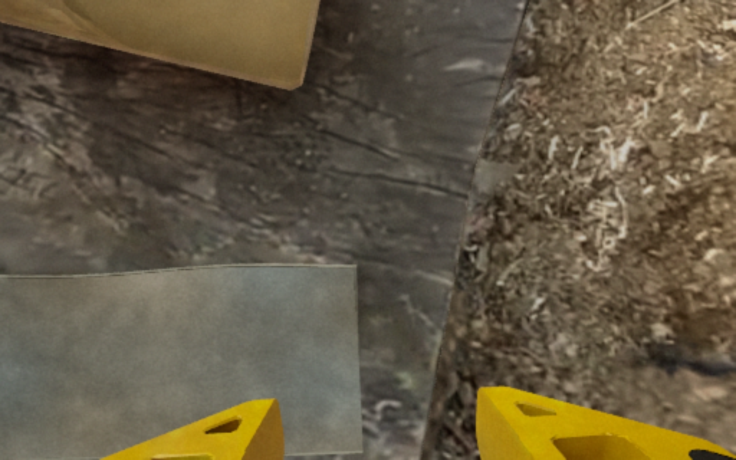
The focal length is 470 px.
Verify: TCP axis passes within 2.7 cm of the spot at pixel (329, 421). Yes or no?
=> No
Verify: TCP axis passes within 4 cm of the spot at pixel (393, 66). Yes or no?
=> No
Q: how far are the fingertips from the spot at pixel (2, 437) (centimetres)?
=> 16.5
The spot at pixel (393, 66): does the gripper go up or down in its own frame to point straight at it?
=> up
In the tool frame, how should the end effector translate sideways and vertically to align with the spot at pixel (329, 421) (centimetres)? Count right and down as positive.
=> [-1.4, 6.3]
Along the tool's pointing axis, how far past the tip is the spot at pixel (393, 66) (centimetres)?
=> 11.6
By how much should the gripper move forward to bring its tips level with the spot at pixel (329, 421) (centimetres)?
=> 5.8
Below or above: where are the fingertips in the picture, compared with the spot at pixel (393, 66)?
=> Below
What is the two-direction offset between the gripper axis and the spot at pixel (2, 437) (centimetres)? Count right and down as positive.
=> [-13.5, 7.1]
